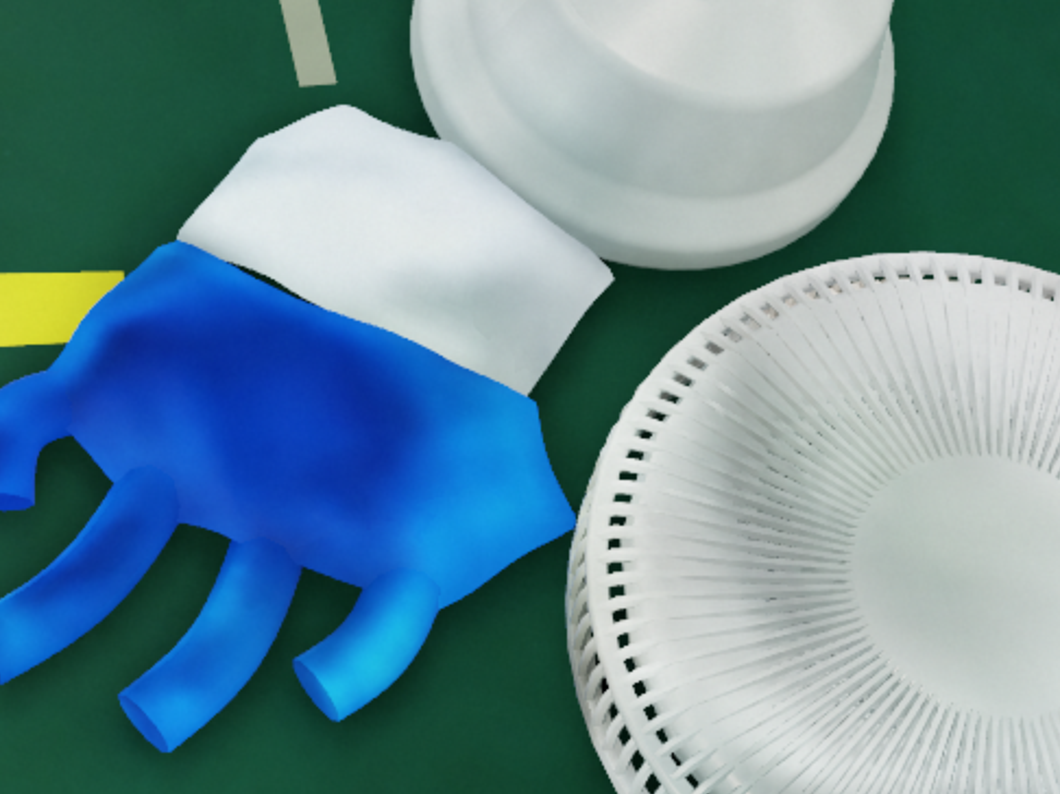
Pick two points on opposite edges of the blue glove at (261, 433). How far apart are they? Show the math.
Actual size: about 13.5 cm
Opposite edges: (119, 283), (435, 616)
Apparent size = sqrt((435 - 119)^2 + (616 - 283)^2) = 459 px
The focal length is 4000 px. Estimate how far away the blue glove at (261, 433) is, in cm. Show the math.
Depth = focal length * actual size / apparent size = 4000 * 13.5 / 459 = 117.6 cm
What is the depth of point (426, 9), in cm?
121.4
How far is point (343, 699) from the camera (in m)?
1.14
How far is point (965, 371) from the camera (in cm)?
115.1
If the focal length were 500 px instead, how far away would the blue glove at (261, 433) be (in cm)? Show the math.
Depth = focal length * actual size / apparent size = 500 * 13.5 / 459 = 14.7 cm
